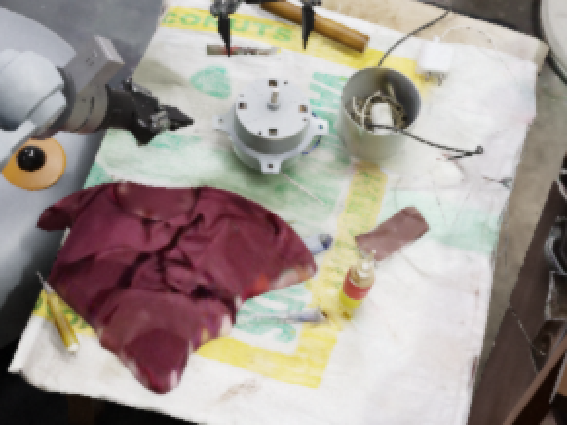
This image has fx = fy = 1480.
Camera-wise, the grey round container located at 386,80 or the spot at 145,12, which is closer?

the grey round container located at 386,80

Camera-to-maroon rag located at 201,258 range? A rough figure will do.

1.9 metres

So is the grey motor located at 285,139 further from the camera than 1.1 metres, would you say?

yes

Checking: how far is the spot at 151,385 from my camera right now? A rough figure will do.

1.8 metres

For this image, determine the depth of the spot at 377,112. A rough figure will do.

2.0 metres

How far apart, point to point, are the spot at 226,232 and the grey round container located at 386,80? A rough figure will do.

0.3 metres

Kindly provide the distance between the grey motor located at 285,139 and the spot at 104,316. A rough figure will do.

0.3 metres

